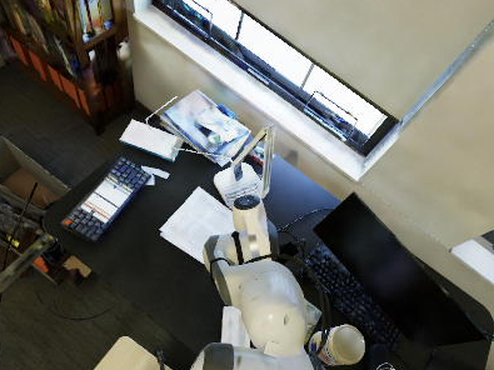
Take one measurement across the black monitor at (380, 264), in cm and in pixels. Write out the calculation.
True size ≈ 53.7 cm
Edge pixels: (331, 211), (453, 344)
Apparent size = sqrt((453 - 331)^2 + (344 - 211)^2) = 180 px
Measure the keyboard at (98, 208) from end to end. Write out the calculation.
True size ≈ 30.6 cm
Edge pixels: (77, 235), (134, 164)
Apparent size = sqrt((134 - 77)^2 + (235 - 164)^2) = 91 px
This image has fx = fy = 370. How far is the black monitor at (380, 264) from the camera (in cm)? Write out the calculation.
Depth = focal length * true size / apparent size = 370 * 53.7 / 180 = 110.4 cm
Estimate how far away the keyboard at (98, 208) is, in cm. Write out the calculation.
Depth = focal length * true size / apparent size = 370 * 30.6 / 91 = 124.4 cm
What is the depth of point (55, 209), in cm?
124.4
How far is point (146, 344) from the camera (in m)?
1.754
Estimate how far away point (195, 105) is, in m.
1.539
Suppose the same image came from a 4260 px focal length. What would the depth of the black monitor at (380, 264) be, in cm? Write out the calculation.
Depth = focal length * true size / apparent size = 4260 * 53.7 / 180 = 1270.9 cm
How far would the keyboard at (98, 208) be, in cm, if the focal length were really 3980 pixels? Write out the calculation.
Depth = focal length * true size / apparent size = 3980 * 30.6 / 91 = 1338.3 cm
